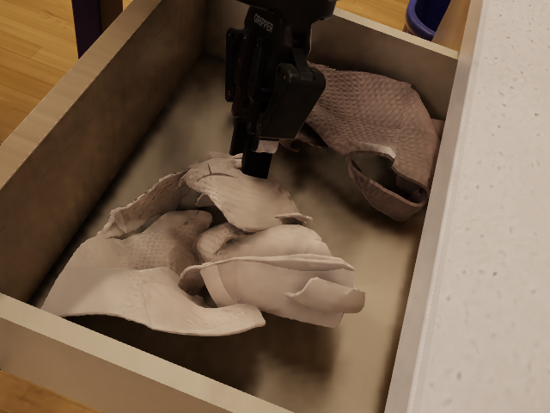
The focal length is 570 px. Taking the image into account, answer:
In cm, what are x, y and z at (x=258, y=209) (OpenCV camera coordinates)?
(-1.2, 0.2, 41.1)

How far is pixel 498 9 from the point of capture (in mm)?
438

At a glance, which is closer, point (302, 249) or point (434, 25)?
point (302, 249)

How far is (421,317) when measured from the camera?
27.4 centimetres

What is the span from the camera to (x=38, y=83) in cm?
145.7

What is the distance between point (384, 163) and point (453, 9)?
0.452m

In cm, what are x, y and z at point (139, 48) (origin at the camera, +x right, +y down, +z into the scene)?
(-10.3, -11.9, 43.4)

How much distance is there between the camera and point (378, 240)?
49.5 centimetres

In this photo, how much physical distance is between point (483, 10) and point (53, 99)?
317 millimetres

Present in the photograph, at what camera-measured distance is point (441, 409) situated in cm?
24.3

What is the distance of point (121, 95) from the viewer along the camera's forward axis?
43.3cm

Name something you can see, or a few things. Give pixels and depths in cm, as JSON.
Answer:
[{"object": "beige cloth", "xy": [134, 273], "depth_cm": 36.9}]

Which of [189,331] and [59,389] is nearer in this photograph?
[189,331]

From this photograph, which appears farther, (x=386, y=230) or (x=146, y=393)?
(x=386, y=230)

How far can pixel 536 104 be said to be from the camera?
0.378 m

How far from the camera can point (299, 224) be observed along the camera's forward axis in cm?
41.9

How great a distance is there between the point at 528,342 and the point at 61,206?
308 mm

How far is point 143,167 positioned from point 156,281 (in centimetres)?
16.3
